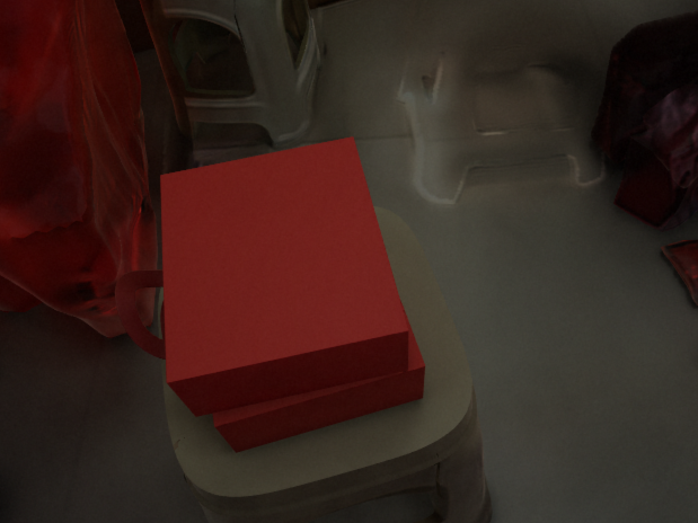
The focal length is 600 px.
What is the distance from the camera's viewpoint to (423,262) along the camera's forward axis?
50.5cm

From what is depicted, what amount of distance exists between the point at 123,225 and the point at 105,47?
0.24 metres

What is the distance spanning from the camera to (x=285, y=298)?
1.187 feet

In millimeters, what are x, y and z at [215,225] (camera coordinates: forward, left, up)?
(397, 88, 23)

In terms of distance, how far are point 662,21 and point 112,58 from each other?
2.709ft

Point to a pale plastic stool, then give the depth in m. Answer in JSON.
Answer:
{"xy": [259, 24], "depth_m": 0.841}

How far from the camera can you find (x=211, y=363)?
342 mm

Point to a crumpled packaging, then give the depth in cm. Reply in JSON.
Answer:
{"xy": [663, 173], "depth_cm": 79.1}

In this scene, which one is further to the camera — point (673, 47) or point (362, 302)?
point (673, 47)

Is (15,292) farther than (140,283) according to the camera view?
Yes

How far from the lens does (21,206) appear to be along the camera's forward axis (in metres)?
0.55

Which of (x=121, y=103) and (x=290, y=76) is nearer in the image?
(x=121, y=103)

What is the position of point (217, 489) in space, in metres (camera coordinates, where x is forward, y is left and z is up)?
(0.414, 0.091, -0.157)

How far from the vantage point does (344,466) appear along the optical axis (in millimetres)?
418

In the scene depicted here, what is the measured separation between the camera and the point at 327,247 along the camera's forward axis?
1.247 ft

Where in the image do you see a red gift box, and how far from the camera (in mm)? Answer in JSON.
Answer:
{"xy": [387, 392], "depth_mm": 411}

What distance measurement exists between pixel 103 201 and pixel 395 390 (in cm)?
38.7

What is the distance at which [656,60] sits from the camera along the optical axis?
35.44 inches

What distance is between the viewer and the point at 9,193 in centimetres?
54.8

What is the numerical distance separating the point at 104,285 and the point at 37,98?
0.19 meters
